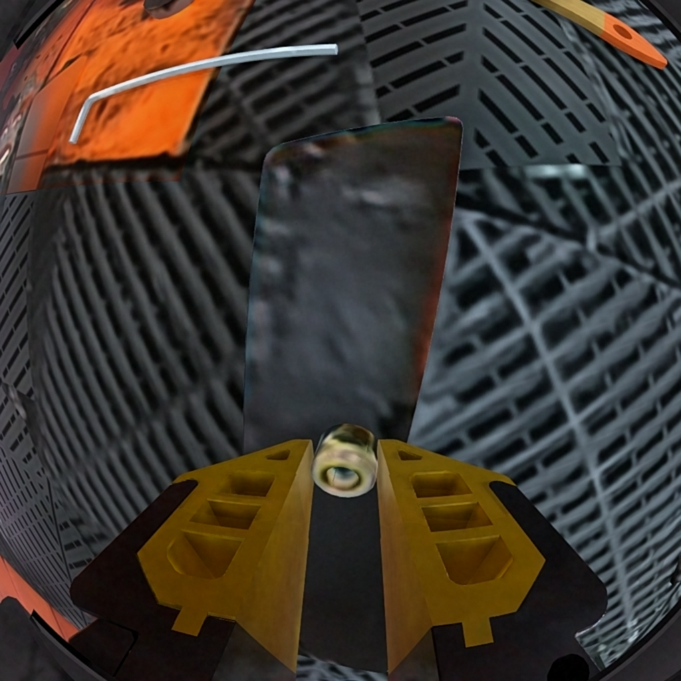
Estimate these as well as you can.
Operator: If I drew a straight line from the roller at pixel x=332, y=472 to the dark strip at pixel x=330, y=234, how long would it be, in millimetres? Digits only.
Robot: 74
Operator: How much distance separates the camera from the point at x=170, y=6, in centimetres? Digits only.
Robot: 11.9
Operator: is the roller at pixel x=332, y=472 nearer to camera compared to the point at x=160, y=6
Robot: Yes
